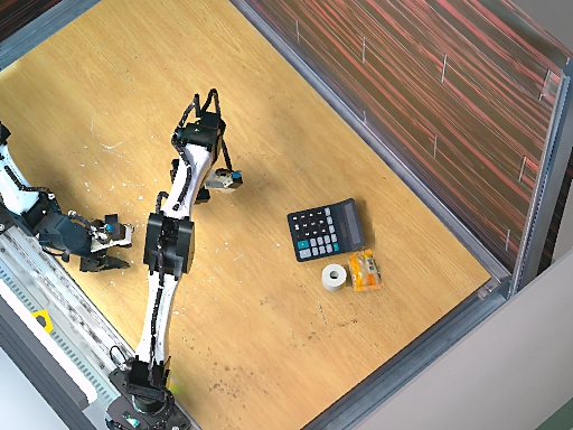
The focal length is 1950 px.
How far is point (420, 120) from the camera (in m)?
4.067
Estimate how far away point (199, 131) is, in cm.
395.9
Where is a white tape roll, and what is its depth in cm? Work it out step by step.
Pixel: (340, 270)
Edge pixels: (334, 264), (334, 292)
Apparent span = 292 − 264 = 28 px
Real span ≈ 6.0 cm
Distance from the camera = focal length × real span / apparent span = 1950 × 6.0 / 28 = 417.9 cm
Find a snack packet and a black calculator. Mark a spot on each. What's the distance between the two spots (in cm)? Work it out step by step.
Snack packet: pixel (362, 274), depth ≈ 418.6 cm
Black calculator: pixel (337, 223), depth ≈ 423.9 cm
Offset in the image plane ≈ 12.1 cm
Depth offset = 423.9 − 418.6 = 5.3 cm
Distance = √(offset in the image plane² + depth offset²) = √(12.1² + 5.3²) = 13.2 cm
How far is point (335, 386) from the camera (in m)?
4.092
